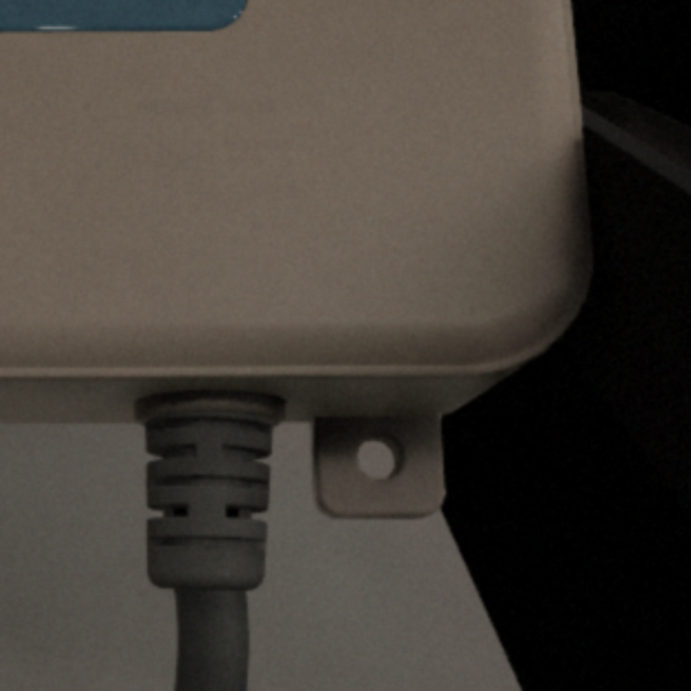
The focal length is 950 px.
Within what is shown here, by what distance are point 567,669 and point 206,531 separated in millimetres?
1609

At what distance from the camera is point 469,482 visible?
1828 mm

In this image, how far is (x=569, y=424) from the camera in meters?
1.711

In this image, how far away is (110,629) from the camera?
0.986ft

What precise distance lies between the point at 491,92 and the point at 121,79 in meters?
0.034

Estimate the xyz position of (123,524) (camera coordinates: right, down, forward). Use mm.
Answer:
(-81, 65, 338)

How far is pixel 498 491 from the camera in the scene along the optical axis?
1772mm

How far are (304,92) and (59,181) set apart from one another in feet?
0.078

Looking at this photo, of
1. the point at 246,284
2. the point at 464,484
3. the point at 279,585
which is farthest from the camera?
the point at 464,484

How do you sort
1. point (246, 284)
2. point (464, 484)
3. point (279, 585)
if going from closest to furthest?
1. point (246, 284)
2. point (279, 585)
3. point (464, 484)

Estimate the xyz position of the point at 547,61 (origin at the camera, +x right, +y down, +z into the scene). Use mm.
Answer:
(18, -26, 92)

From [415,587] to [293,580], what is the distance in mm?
75

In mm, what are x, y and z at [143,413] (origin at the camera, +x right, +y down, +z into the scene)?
(-19, 7, 89)

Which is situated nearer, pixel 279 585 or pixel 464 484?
pixel 279 585

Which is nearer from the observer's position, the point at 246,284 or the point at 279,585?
the point at 246,284

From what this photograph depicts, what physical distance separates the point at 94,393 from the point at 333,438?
0.028 meters

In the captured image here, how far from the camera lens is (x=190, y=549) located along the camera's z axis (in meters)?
0.085

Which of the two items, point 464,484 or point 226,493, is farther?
point 464,484

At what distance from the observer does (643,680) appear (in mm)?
1465

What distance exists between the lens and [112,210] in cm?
8.3

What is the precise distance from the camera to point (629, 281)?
0.081 meters

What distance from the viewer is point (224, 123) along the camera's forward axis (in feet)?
0.282

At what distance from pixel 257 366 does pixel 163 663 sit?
0.251 metres
